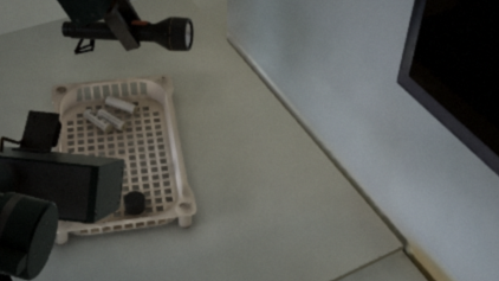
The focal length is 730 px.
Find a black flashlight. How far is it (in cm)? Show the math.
Location: (163, 34)
Opposite edges: (134, 33), (193, 33)
Apparent size = 193 − 134 = 59 px
Physical size ≈ 8.7 cm
Depth = focal length × physical size / apparent size = 730 × 8.7 / 59 = 107.6 cm
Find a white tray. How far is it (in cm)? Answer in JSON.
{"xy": [62, 95], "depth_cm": 106.9}
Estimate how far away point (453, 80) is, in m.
0.605
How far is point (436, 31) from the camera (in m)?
0.605
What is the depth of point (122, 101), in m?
1.088
